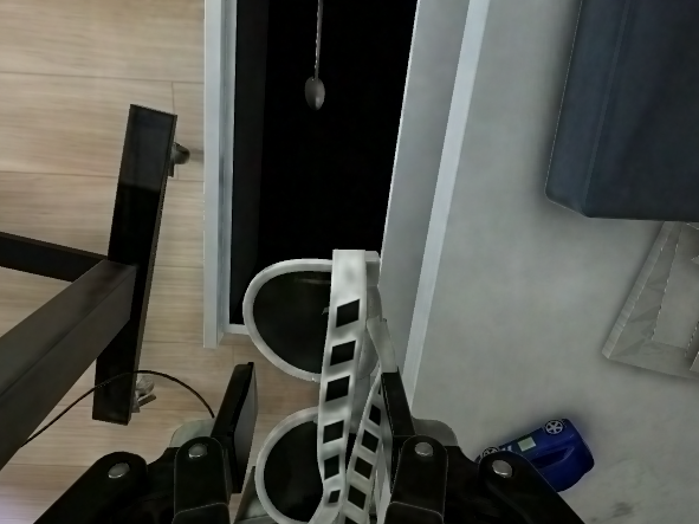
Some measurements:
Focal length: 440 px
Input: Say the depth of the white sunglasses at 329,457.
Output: About 13.9 cm from the camera.
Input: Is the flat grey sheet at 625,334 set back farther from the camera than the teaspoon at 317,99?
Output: No
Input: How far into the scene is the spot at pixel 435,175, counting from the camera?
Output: Approximately 43.5 cm.
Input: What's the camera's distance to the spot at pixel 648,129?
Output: 17.9 cm from the camera.
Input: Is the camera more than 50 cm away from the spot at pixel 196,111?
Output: Yes
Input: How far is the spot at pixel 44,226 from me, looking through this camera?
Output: 83.7 cm or so.
